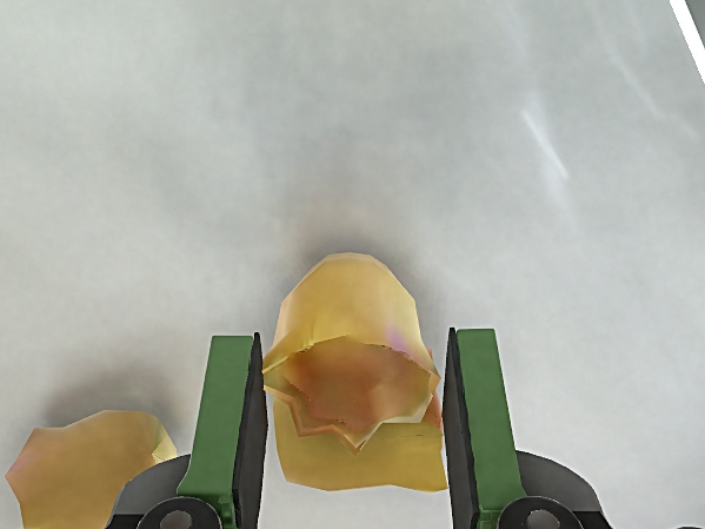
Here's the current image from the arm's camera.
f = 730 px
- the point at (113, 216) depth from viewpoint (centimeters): 16.2
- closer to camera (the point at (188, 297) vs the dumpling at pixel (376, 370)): dumpling at pixel (376, 370)
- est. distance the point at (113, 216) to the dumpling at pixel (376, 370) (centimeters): 6.9
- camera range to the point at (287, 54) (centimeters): 14.4
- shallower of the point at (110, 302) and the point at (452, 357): point at (452, 357)
